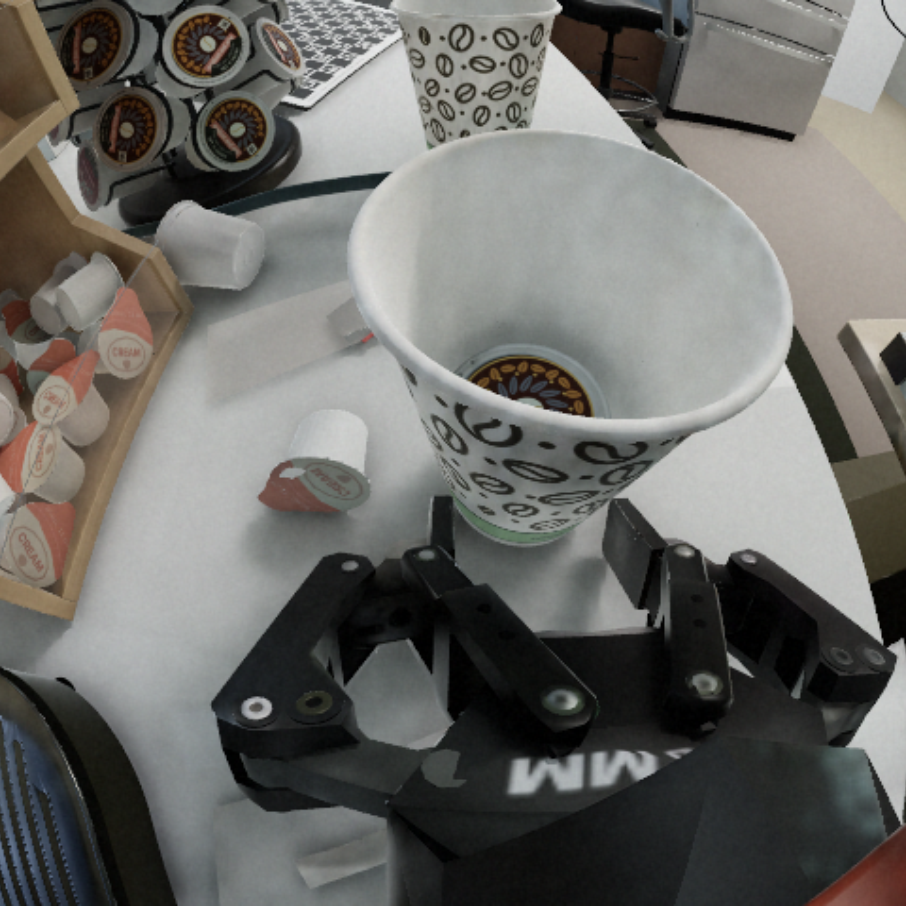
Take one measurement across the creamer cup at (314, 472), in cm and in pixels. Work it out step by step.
True size ~ 3.7 cm
Opposite edges: (314, 413), (314, 511)
Apparent size = 511 - 413 = 98 px
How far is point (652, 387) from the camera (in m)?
0.140
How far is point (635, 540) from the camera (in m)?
0.139
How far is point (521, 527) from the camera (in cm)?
14.3
